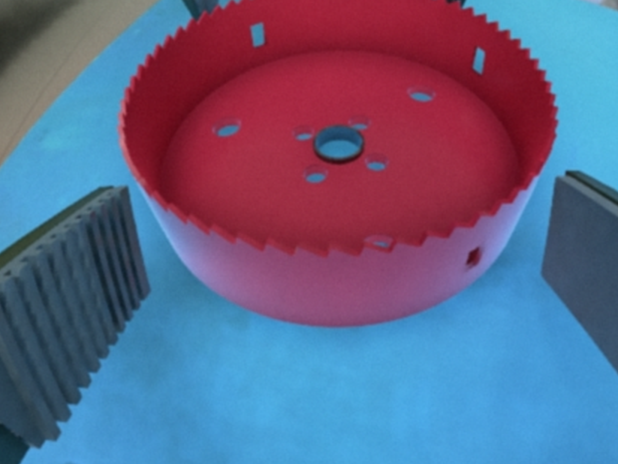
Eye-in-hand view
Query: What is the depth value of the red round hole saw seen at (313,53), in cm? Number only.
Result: 16.5
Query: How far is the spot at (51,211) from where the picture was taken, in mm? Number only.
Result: 134
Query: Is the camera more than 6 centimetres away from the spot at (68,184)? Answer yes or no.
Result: Yes
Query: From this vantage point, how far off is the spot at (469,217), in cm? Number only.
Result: 11.3
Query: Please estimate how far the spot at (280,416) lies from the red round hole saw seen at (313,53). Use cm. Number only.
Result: 13.5
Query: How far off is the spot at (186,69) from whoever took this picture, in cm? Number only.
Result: 13.8
